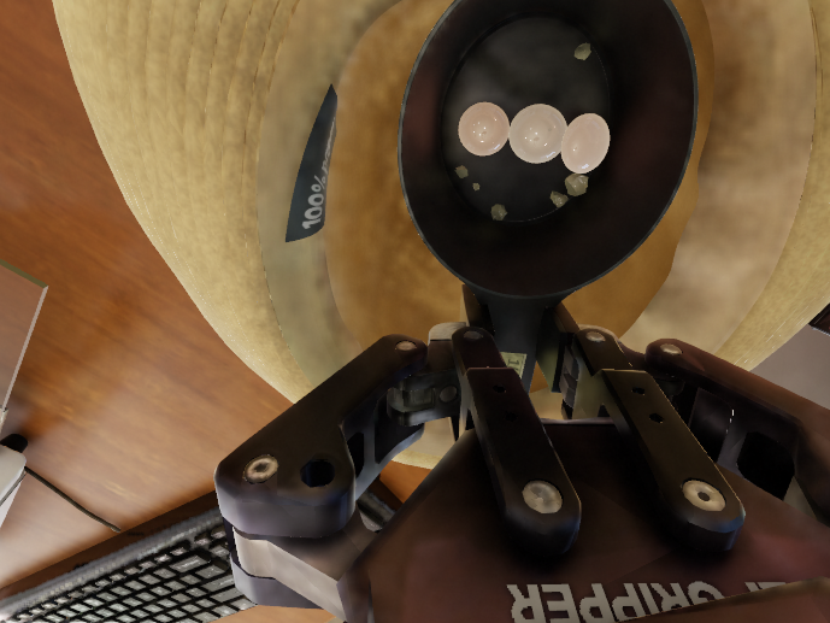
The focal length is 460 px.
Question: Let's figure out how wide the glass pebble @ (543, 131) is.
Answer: 0.018 m

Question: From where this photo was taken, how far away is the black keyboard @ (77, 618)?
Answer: 0.429 m

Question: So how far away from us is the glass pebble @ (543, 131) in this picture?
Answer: 0.150 m

